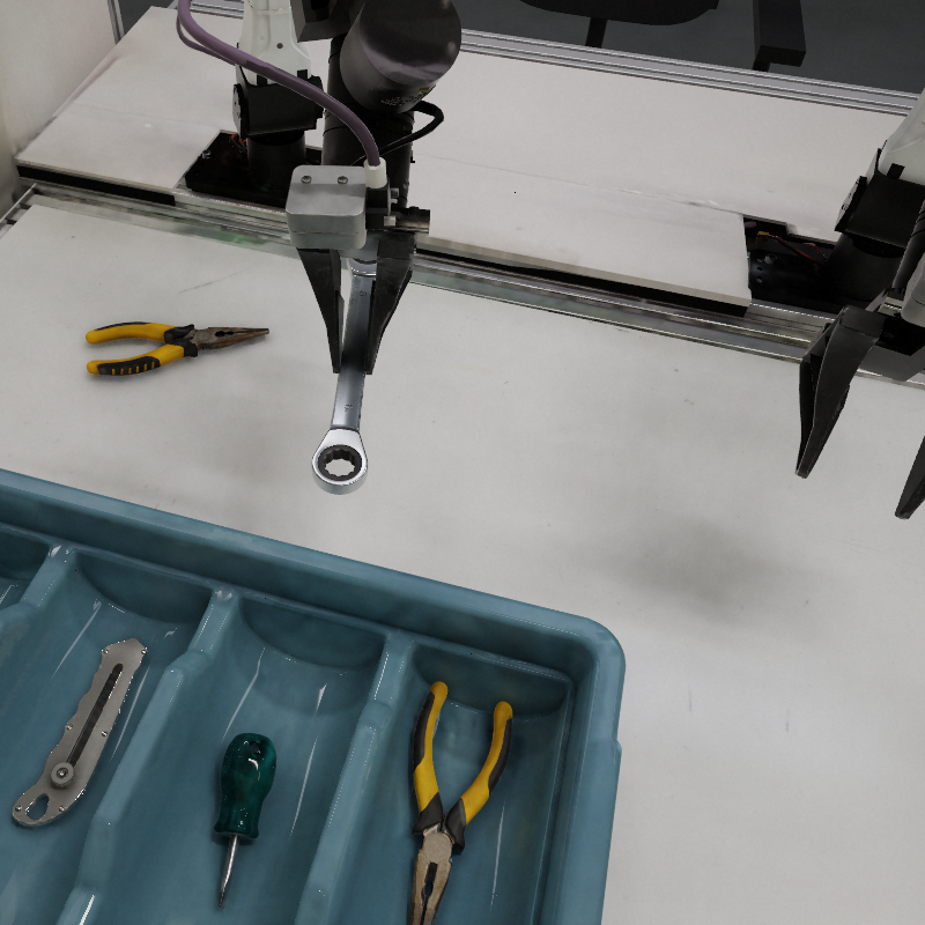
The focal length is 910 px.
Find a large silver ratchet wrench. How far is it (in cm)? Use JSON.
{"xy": [341, 445], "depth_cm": 59.3}
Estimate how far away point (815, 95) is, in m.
1.21
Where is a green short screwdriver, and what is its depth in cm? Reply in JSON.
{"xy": [245, 759], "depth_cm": 55.9}
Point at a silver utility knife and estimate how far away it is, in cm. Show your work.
Pixel: (58, 785)
Opposite edges: (33, 826), (139, 641)
Apparent span = sqrt((139 - 33)^2 + (826 - 641)^2) = 213 px
Physical span: about 13.3 cm
Distance = focal length * physical span / apparent span = 910 * 13.3 / 213 = 56.8 cm
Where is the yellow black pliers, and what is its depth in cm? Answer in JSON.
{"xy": [437, 866], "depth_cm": 54.5}
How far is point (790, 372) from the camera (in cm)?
85.4
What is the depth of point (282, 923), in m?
0.52
